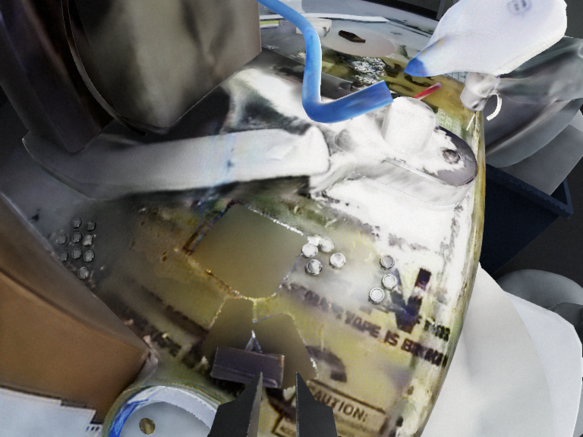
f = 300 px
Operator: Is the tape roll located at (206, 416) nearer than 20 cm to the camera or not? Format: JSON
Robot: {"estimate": true}
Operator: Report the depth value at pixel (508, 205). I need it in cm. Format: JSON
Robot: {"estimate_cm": 68.3}
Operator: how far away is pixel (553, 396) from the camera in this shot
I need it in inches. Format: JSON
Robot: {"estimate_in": 7.6}
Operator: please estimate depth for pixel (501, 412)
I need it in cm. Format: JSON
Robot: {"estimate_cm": 18.6}
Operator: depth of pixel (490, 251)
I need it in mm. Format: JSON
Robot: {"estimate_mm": 846}
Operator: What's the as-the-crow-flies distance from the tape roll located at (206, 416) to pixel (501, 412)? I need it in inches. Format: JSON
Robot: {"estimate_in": 10.1}
